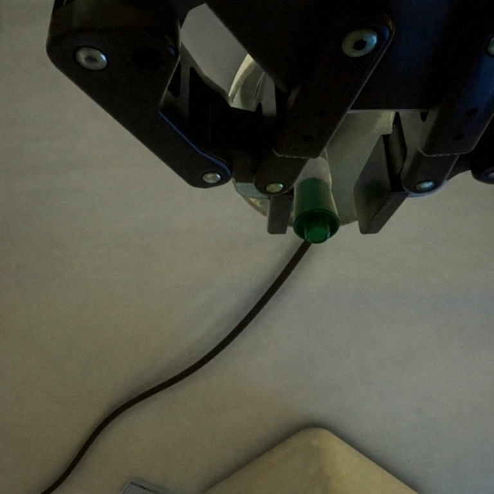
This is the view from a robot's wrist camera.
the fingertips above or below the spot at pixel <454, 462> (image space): Above.
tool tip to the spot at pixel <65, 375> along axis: 24 cm.
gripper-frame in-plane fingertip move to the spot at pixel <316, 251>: 2 cm right; 4 cm up.
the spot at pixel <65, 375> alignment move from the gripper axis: 19 cm left; 4 cm down.
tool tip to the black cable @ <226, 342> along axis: 18 cm.
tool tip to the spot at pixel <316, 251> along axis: 15 cm.
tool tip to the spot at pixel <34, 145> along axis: 8 cm.
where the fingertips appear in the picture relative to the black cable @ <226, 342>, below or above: Above.
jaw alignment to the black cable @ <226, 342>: 4 cm left; 2 cm down.
